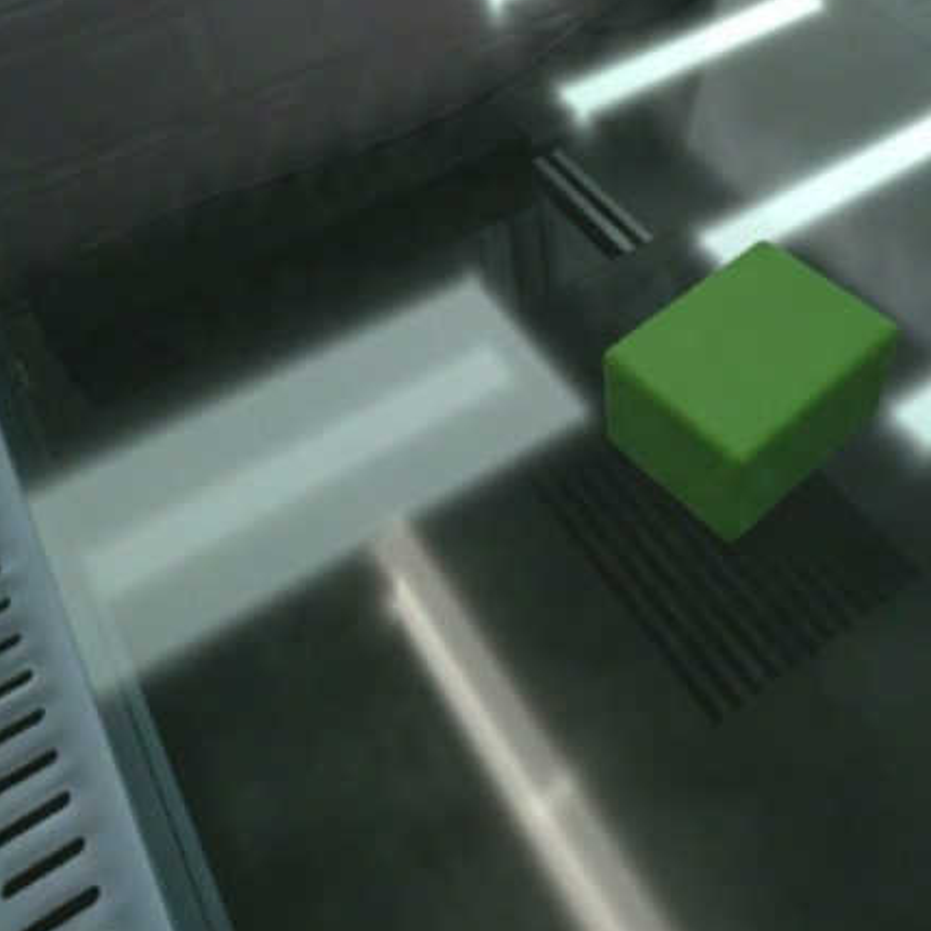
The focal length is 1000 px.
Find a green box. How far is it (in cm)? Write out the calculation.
Location: (741, 393)
Edges: (644, 469), (843, 290)
Size in pixels = √((843 − 644)² + (469 − 290)²) = 268 px
True size ≈ 6.6 cm
Depth = focal length × true size / size in pixels = 1000 × 6.6 / 268 = 24.6 cm
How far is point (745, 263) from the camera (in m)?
0.253
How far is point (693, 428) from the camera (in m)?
0.223
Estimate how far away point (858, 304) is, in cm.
24.3
